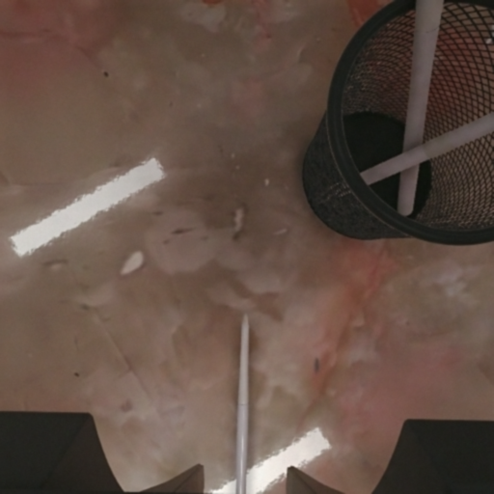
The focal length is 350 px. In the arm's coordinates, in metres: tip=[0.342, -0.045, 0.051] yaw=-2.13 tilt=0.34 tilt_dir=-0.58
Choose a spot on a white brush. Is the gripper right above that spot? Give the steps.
White brush: at (238, 490)
Going straight down, the gripper lands at: (245, 406)
Gap right in the image ≈ -0.003 m
Gap up in the image ≈ -0.048 m
Image right, in the arm's axes = (cos(yaw), sin(yaw)) = (cos(-2.13), sin(-2.13)) = (-0.531, -0.848)
Image up, in the arm's axes = (-sin(yaw), cos(yaw)) = (0.848, -0.531)
Move = gap right * image right + gap up * image up = -0.003 * (-0.531, -0.848) + (-0.048) * (0.848, -0.531) = (-0.039, 0.028) m
Goal = tip + move = (0.342, -0.045) + (-0.039, 0.028) = (0.303, -0.017) m
Length of the move = sqrt((-0.039)^2 + 0.028^2) = 0.048 m
Lined up (within 0.02 m)? 0.048 >= 0.02, so no
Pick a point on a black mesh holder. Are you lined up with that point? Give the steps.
Black mesh holder: at (363, 149)
Going straight down, the gripper lands at: (245, 406)
Gap right in the image ≈ 0.068 m
Gap up in the image ≈ 0.151 m
Image right, in the arm's axes = (cos(yaw), sin(yaw)) = (cos(-2.13), sin(-2.13)) = (-0.531, -0.848)
Image up, in the arm's axes = (-sin(yaw), cos(yaw)) = (0.848, -0.531)
Move = gap right * image right + gap up * image up = 0.068 * (-0.531, -0.848) + 0.151 * (0.848, -0.531) = (0.092, -0.138) m
Goal = tip + move = (0.342, -0.045) + (0.092, -0.138) = (0.434, -0.183) m
Length of the move = sqrt(0.092^2 + (-0.138)^2) = 0.166 m
Lined up (within 0.02 m)? 0.166 >= 0.02, so no
